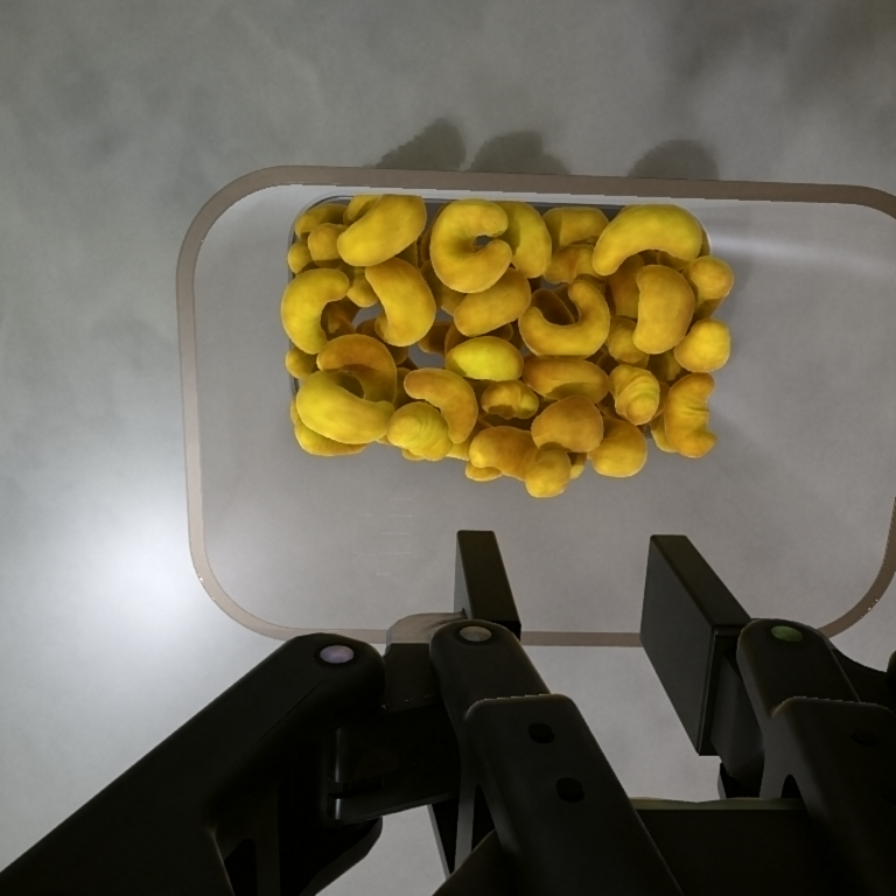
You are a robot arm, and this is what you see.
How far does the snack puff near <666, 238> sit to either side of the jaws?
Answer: 5.2 cm to the right.
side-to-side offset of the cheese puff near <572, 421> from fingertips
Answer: 2.1 cm to the right.
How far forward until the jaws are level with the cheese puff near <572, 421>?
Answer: About 11.9 cm.
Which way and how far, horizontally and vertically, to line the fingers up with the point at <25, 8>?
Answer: 15.5 cm to the left, 12.3 cm up.
